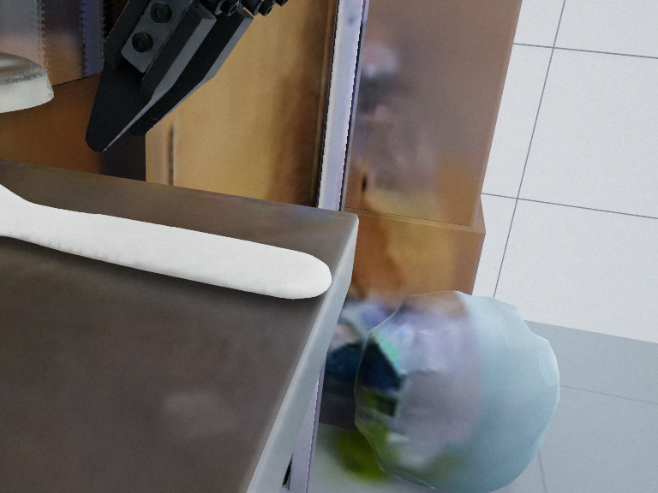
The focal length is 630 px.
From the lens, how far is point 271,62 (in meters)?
0.89

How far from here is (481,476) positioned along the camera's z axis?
1.15 metres

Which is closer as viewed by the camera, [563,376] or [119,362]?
[119,362]

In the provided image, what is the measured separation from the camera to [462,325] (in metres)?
1.07

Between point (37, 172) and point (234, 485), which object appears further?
point (37, 172)

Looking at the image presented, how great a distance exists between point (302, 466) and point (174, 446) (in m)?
1.06

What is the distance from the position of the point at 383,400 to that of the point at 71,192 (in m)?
0.91

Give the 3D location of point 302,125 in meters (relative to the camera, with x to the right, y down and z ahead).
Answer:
(-0.040, -0.177, 0.918)

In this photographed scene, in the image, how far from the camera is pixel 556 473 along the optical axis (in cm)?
131.8

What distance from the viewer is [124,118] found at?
0.637ft

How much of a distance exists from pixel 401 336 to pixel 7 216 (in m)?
0.89

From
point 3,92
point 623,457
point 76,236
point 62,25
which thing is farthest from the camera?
point 623,457

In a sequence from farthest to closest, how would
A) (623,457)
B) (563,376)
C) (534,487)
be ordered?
(563,376), (623,457), (534,487)

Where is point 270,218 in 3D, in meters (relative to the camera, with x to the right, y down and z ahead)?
(-0.028, -0.013, 0.297)

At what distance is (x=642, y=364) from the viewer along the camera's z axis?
5.735 feet

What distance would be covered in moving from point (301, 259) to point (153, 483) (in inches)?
4.39

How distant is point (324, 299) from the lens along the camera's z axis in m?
0.23

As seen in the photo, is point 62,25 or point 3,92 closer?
point 3,92

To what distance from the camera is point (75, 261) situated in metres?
0.24

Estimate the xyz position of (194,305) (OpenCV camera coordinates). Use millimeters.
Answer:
(-47, 21, 216)

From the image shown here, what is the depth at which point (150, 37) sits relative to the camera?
0.577 ft

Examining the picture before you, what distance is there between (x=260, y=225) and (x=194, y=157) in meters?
0.71

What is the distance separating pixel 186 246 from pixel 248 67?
71.2 cm
